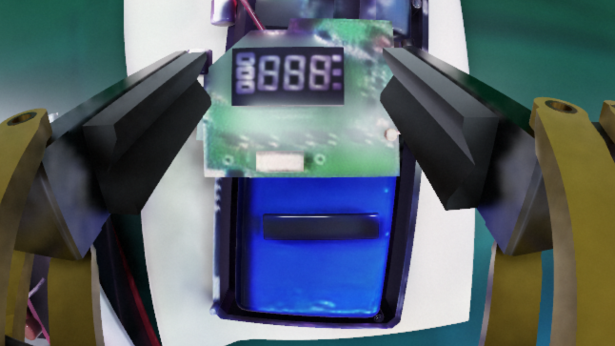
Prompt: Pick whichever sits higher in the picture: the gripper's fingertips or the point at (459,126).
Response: the gripper's fingertips

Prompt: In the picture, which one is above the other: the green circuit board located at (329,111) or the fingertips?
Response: the fingertips

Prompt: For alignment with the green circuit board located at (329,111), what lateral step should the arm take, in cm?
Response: right by 1.4 cm

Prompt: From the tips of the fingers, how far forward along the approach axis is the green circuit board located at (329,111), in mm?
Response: 13 mm

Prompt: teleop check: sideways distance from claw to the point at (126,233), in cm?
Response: left by 11.0 cm

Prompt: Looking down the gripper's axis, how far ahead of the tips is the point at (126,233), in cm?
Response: 2.6 cm

